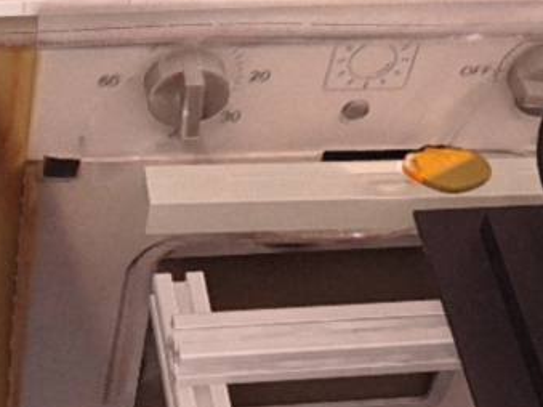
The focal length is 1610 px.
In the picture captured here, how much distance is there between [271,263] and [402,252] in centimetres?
7.4

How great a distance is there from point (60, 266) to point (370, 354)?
0.29 m

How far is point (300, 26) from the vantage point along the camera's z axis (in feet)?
2.49

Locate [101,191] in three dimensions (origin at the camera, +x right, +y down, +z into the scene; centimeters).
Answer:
(-8.6, -0.6, 81.5)

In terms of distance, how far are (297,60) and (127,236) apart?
14.2cm

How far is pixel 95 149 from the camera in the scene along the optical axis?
796 millimetres

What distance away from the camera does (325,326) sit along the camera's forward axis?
610 mm

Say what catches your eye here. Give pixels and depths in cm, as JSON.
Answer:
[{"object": "oven knob", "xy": [189, 101], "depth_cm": 74.8}]

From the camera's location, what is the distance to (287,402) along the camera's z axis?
1.01 metres

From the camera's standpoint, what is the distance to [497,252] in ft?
2.05

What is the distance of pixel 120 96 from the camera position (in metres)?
0.77

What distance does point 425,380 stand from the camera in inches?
39.95

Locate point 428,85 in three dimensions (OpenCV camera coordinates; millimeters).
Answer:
(77, -58, 807)

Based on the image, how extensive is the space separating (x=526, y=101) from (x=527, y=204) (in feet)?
0.44

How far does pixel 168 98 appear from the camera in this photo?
75.8 centimetres
